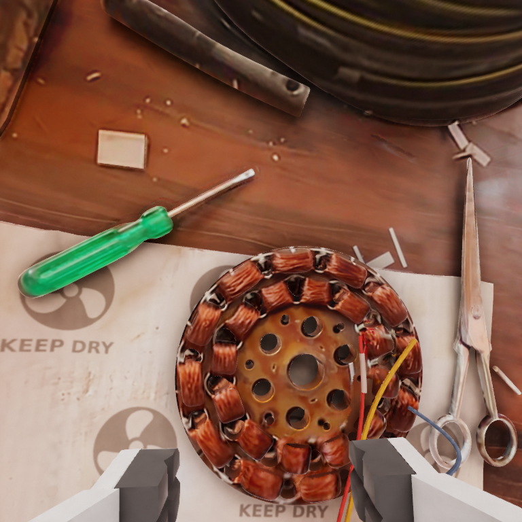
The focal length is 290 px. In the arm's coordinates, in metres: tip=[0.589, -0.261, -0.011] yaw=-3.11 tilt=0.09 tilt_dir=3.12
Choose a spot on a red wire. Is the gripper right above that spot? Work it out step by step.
Red wire: pixel (363, 391)
Spot straight below the gripper: (248, 381)
Error right in the image ~ 0.056 m
Error up in the image ~ -0.005 m
Image right, in the arm's axes = (cos(yaw), sin(yaw)) = (cos(-3.11), sin(-3.11)) = (-1.000, -0.032)
Image up, in the arm's axes = (-sin(yaw), cos(yaw)) = (0.032, -1.000)
Move = error right * image right + error up * image up = 0.056 * (-1.000, -0.032) + (-0.005) * (0.032, -1.000) = (-0.056, 0.003) m
New position = tip + move = (0.589, -0.261) + (-0.056, 0.003) = (0.533, -0.258) m
Distance to move = sqrt((-0.056)**2 + 0.003**2) = 0.056 m
Lined up (within 0.02 m)? 0.056 >= 0.02, so no
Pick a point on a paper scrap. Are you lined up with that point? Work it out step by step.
Paper scrap: pixel (124, 152)
Spot straight below the gripper: (248, 381)
Error right in the image ~ -0.067 m
Error up in the image ~ 0.126 m
Image right, in the arm's axes = (cos(yaw), sin(yaw)) = (cos(-3.11), sin(-3.11)) = (-1.000, -0.032)
Image up, in the arm's axes = (-sin(yaw), cos(yaw)) = (0.032, -1.000)
Move = error right * image right + error up * image up = -0.067 * (-1.000, -0.032) + 0.126 * (0.032, -1.000) = (0.071, -0.124) m
New position = tip + move = (0.589, -0.261) + (0.071, -0.124) = (0.660, -0.385) m
Distance to move = sqrt(0.071**2 + (-0.124)**2) = 0.143 m
Lined up (within 0.02 m)? 0.143 >= 0.02, so no
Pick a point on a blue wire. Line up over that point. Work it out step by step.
Blue wire: pixel (458, 456)
Spot straight below the gripper: (248, 381)
Error right in the image ~ 0.090 m
Error up in the image ~ -0.028 m
Image right, in the arm's axes = (cos(yaw), sin(yaw)) = (cos(-3.11), sin(-3.11)) = (-1.000, -0.032)
Image up, in the arm's axes = (-sin(yaw), cos(yaw)) = (0.032, -1.000)
Move = error right * image right + error up * image up = 0.090 * (-1.000, -0.032) + (-0.028) * (0.032, -1.000) = (-0.091, 0.025) m
New position = tip + move = (0.589, -0.261) + (-0.091, 0.025) = (0.498, -0.236) m
Distance to move = sqrt((-0.091)**2 + 0.025**2) = 0.094 m
Lined up already (within 0.02 m)? 0.094 >= 0.02, so no
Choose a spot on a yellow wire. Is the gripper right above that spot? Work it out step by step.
Yellow wire: pixel (378, 398)
Spot straight below the gripper: (248, 381)
Error right in the image ~ 0.064 m
Error up in the image ~ -0.009 m
Image right, in the arm's axes = (cos(yaw), sin(yaw)) = (cos(-3.11), sin(-3.11)) = (-1.000, -0.032)
Image up, in the arm's axes = (-sin(yaw), cos(yaw)) = (0.032, -1.000)
Move = error right * image right + error up * image up = 0.064 * (-1.000, -0.032) + (-0.009) * (0.032, -1.000) = (-0.064, 0.007) m
New position = tip + move = (0.589, -0.261) + (-0.064, 0.007) = (0.525, -0.254) m
Distance to move = sqrt((-0.064)**2 + 0.007**2) = 0.064 m
Lined up (within 0.02 m)? 0.064 >= 0.02, so no
